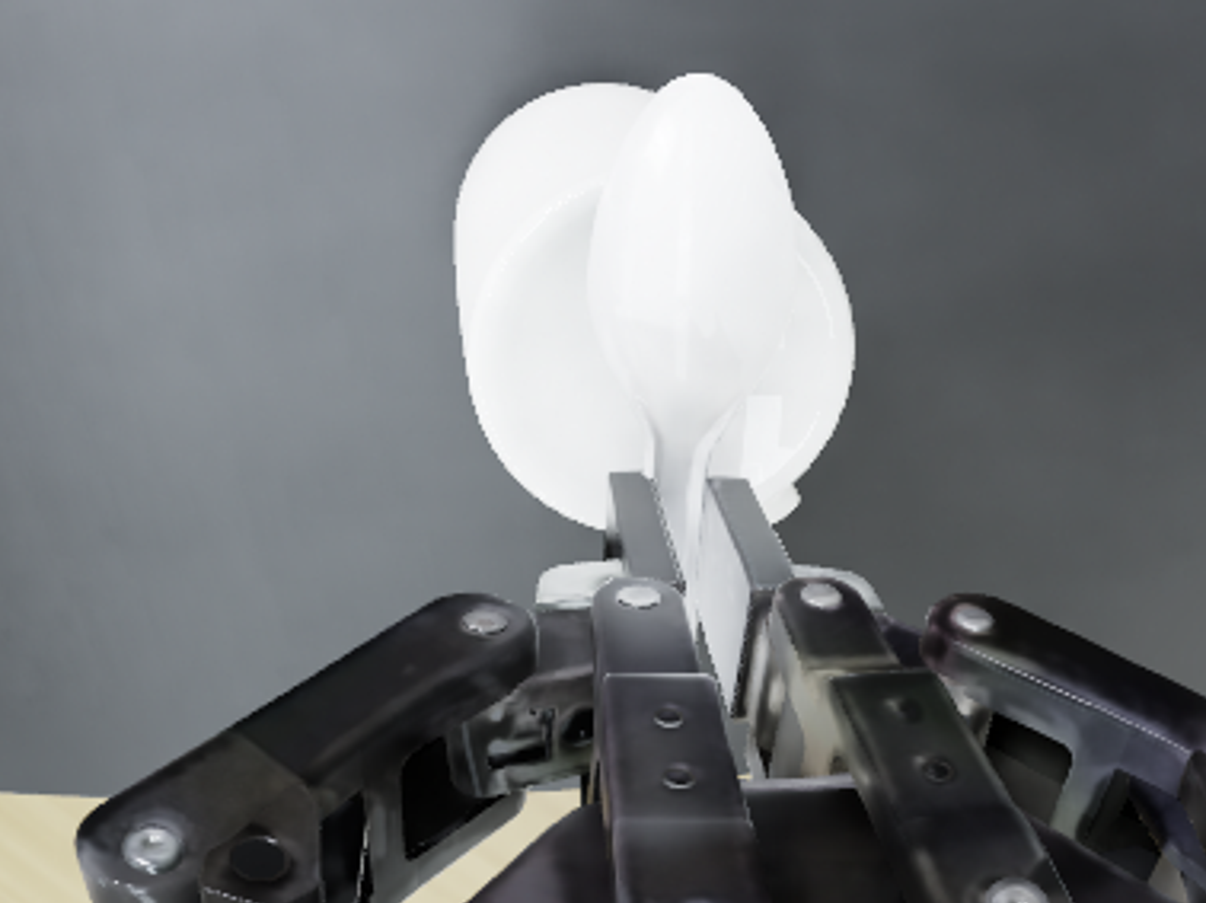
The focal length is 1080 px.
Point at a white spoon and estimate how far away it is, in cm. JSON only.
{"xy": [716, 170], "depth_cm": 14.2}
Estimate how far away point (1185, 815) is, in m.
0.092
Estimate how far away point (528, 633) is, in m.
0.118
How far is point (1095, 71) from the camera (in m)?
0.285
